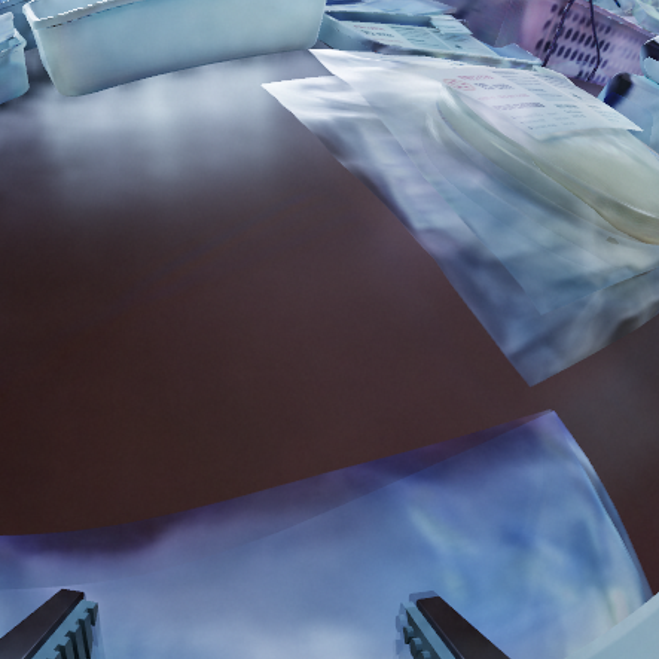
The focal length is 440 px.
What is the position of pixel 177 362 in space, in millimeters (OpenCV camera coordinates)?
(-39, 8, 108)

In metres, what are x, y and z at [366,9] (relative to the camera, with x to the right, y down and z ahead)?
(0.051, -0.320, 0.360)

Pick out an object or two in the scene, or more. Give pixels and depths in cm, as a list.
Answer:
- white tub (256, 6): 22.1 cm

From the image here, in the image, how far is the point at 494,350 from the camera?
0.12 metres

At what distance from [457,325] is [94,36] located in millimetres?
235

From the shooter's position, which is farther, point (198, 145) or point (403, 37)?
point (403, 37)

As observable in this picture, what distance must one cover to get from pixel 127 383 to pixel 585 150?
0.640ft

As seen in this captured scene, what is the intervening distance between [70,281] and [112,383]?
0.141 ft

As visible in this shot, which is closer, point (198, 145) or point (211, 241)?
point (211, 241)

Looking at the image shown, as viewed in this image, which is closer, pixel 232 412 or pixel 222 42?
pixel 232 412

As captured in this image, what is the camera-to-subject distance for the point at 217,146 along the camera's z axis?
17.4cm

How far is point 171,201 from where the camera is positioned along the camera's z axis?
0.484 ft

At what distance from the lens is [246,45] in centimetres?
24.0

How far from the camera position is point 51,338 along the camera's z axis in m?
0.11

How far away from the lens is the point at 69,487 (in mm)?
84

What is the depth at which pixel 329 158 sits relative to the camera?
175 millimetres

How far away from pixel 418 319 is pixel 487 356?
2.3 cm

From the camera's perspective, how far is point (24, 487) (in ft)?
0.27
